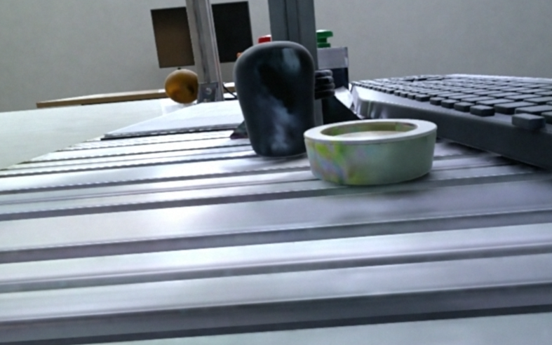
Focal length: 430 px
Out of the point at (2, 210) and the orange at (176, 87), the one further from the camera is the orange at (176, 87).
From the camera's viewpoint, the closer of the paper sheet at (207, 111) and the black computer mouse at (280, 107) is the black computer mouse.
The estimated depth of the point at (272, 109) from the camera is 214 mm.
